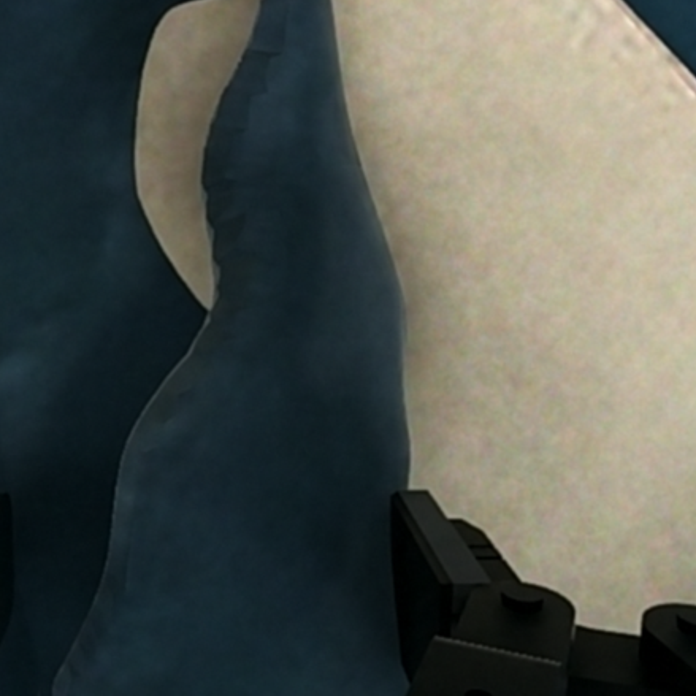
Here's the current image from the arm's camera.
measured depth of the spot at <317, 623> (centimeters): 13.6
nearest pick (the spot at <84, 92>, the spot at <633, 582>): spot at <84, 92>
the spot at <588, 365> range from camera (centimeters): 19.2
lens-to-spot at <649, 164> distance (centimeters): 18.5
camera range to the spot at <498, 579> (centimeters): 13.2
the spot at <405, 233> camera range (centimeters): 18.0
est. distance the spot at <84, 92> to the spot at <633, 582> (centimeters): 14.7
